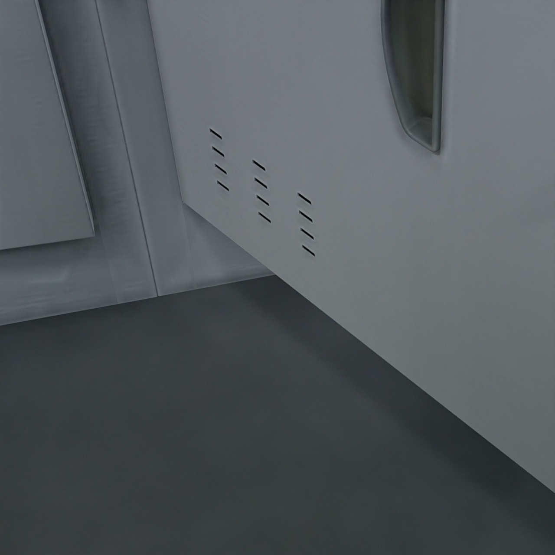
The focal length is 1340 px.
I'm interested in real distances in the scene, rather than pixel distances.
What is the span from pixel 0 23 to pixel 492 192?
269 millimetres

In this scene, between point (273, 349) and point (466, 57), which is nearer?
point (466, 57)

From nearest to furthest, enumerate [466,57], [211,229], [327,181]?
[466,57] → [327,181] → [211,229]

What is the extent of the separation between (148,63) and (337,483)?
25.4cm

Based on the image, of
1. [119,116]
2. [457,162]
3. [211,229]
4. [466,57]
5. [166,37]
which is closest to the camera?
[466,57]

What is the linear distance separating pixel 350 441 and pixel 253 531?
0.260 ft

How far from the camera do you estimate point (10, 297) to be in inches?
32.62

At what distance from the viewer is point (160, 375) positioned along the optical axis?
0.810m

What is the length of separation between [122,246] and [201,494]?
0.162 meters

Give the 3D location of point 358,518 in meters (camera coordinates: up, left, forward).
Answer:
(-0.132, -0.045, 0.735)

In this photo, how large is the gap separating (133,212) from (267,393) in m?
0.134

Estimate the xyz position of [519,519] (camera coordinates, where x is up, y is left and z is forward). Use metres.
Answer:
(-0.131, -0.131, 0.727)

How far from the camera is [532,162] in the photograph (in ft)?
1.688

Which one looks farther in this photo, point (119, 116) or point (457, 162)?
point (119, 116)

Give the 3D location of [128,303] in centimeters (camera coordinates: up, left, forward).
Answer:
(-1.7, 9.4, 85.0)

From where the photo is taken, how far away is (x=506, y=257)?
564 mm

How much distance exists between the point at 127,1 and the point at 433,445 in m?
0.299

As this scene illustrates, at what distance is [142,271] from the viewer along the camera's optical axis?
2.732 feet

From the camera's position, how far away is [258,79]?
0.643 metres

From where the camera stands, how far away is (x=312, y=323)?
829mm

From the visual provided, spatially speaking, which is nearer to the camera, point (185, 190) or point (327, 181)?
point (327, 181)

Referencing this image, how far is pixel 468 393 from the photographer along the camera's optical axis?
0.655 metres

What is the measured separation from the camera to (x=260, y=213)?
72.5 cm
